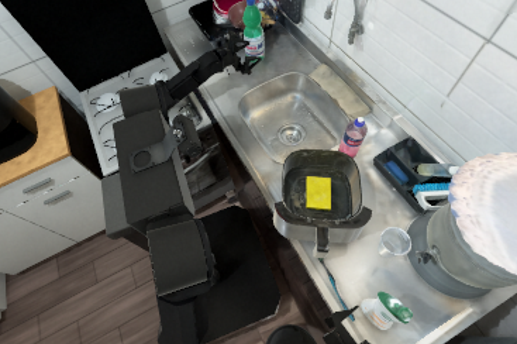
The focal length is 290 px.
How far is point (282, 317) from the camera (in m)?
1.63
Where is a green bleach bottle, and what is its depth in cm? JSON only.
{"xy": [252, 11], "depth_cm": 118.2}
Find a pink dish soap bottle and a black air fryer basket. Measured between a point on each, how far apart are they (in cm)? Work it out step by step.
Pink dish soap bottle: pixel (350, 144), depth: about 93.1 cm
Black air fryer basket: pixel (314, 162), depth: about 102.2 cm
Offset in the image plane: about 10.9 cm
Depth offset = 102.2 - 93.1 = 9.1 cm
Total distance = sqrt(offset in the image plane^2 + depth offset^2) = sqrt(10.9^2 + 9.1^2) = 14.2 cm
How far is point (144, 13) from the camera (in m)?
1.35
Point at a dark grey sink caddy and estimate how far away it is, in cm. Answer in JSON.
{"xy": [406, 148], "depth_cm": 104.5}
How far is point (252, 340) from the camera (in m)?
1.59
